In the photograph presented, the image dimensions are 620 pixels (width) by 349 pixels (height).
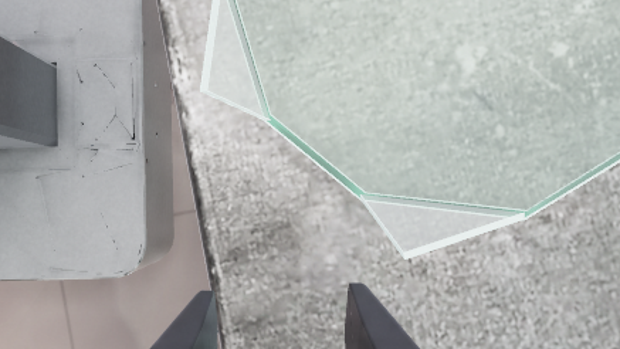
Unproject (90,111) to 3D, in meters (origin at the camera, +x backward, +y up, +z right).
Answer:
(-0.772, 0.090, -0.313)

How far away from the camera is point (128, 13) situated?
782 mm

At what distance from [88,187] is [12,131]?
0.479 feet

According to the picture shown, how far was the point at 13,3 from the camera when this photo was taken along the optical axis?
77.6 centimetres

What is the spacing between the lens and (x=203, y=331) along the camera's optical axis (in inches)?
3.69

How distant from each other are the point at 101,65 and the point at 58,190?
0.617ft

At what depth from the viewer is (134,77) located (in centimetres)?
77.8

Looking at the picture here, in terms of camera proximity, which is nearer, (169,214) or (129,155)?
(129,155)

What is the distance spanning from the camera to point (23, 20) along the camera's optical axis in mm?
775

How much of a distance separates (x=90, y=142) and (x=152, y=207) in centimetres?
12.9

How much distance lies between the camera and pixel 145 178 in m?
0.77

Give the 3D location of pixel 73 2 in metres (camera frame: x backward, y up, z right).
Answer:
(-0.779, 0.247, -0.340)

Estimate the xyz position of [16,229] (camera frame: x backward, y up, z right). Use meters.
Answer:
(-0.760, -0.078, -0.416)

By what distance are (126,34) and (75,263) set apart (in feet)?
1.09

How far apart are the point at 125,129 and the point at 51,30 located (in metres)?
0.18

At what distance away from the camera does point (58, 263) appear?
76.0 centimetres

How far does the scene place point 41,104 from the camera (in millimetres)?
724

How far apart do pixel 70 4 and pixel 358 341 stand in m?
0.82

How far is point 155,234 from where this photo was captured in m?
0.82
